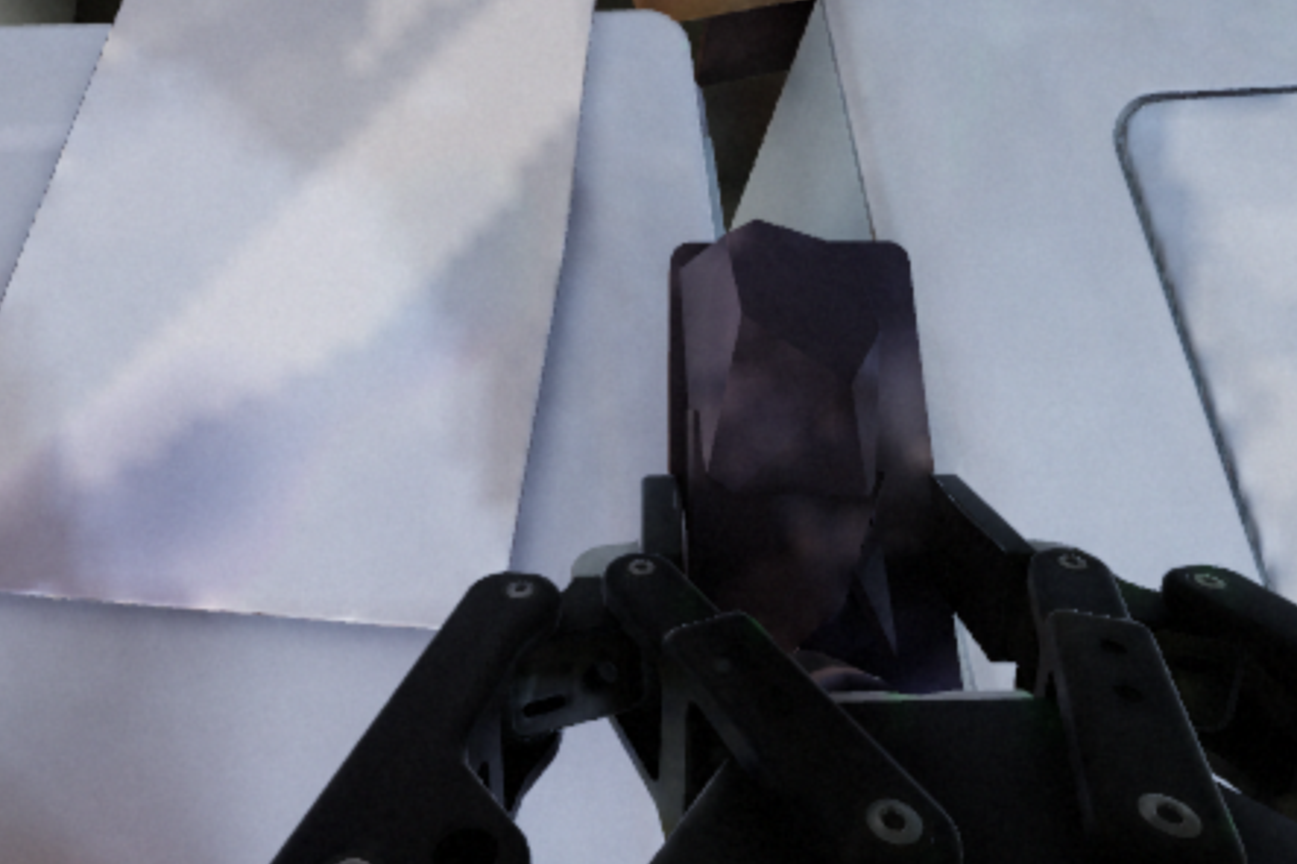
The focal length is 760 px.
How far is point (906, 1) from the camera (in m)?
0.29
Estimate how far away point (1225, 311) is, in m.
0.25
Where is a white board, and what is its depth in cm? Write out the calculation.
Position in the image: (180, 332)
Endpoints: (42, 199), (561, 269)
Span in pixels = √((561 − 42)² + (269 − 199)²) = 524 px
Actual span ≈ 15.8 cm
Depth = focal length × actual span ÷ span in pixels = 760 × 15.8 ÷ 524 = 22.9 cm
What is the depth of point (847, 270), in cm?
14.3
